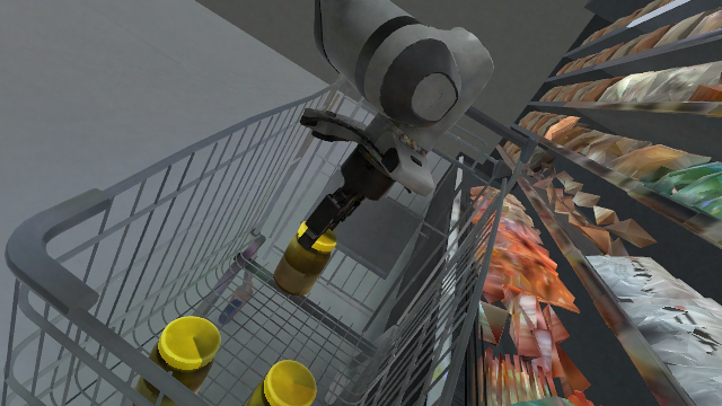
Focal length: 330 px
- I want to know how far the metal shopping cart at (x=386, y=224) is from the camera. Answer in cm.
- 69.9 centimetres.
- I want to know how far the jar at (x=291, y=280) is from the camera. Answer in cm.
- 50.9 centimetres.
- I want to know how far the surface at (x=373, y=350) is from the camera. Answer in cm.
- 68.7 centimetres.
- I want to know how far the surface at (x=373, y=173) is from the camera. Answer in cm.
- 43.3 centimetres.
- I want to know how far the surface at (x=346, y=74) is from the camera. Answer in cm.
- 36.6 centimetres.
- I want to know how far the surface at (x=430, y=56) is from the camera. Answer in cm.
- 30.5 centimetres.
- what is distance of the surface at (x=49, y=220) to the camera
Answer in cm.
- 22.4 centimetres.
